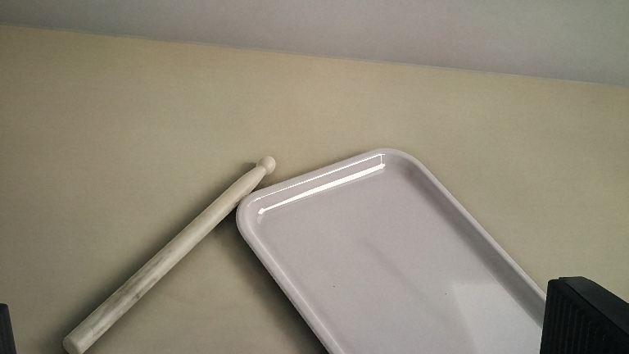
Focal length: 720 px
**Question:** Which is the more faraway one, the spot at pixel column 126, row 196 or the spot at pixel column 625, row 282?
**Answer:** spot at pixel column 625, row 282

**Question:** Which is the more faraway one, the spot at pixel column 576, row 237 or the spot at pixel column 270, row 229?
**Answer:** spot at pixel column 576, row 237

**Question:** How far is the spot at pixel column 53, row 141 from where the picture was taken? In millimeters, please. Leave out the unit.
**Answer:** 543

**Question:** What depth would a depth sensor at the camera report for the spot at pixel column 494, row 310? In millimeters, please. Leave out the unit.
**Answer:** 558

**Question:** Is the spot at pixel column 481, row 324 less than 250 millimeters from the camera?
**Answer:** No.

